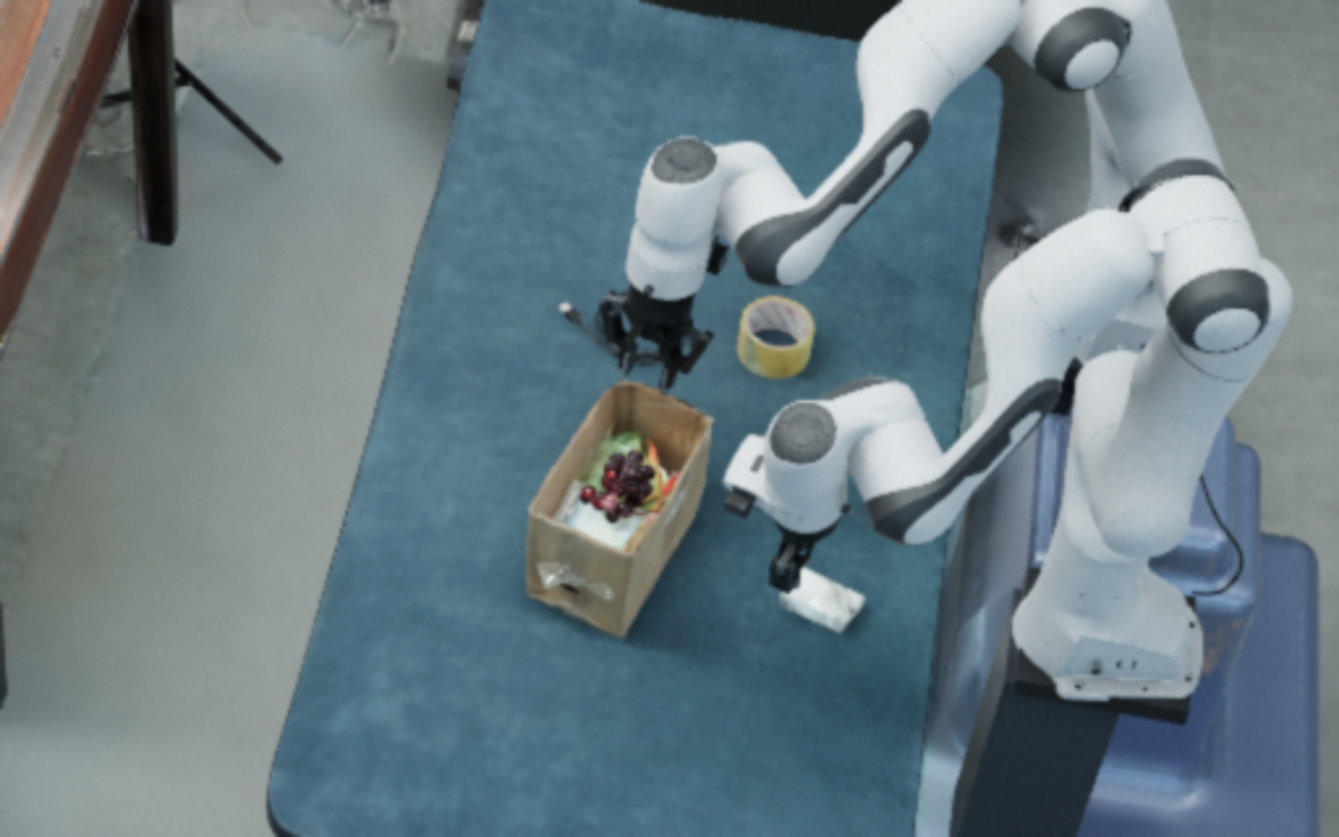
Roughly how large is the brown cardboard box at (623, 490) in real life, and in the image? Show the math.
Real size ≈ 28.1 cm
Opposite edges: (556, 606), (677, 400)
Size in pixels = √((677 - 556)² + (606 - 400)²) = 239 px
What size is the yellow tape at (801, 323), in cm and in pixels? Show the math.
Real size ≈ 10.4 cm
Opposite edges: (767, 376), (783, 298)
Size in pixels = √((783 - 767)² + (376 - 298)²) = 80 px
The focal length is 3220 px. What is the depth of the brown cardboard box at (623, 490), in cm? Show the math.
Distance from the camera = focal length · real size / size in pixels = 3220 · 28.1 / 239 = 378.6 cm
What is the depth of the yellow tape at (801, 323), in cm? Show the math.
Distance from the camera = focal length · real size / size in pixels = 3220 · 10.4 / 80 = 418.6 cm
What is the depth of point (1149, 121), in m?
3.725
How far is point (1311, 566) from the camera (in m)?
4.487
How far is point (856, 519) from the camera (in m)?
3.880
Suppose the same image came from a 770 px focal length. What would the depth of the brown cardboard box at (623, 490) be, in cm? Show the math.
Distance from the camera = focal length · real size / size in pixels = 770 · 28.1 / 239 = 90.5 cm
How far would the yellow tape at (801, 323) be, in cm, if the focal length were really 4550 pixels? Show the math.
Distance from the camera = focal length · real size / size in pixels = 4550 · 10.4 / 80 = 591.5 cm
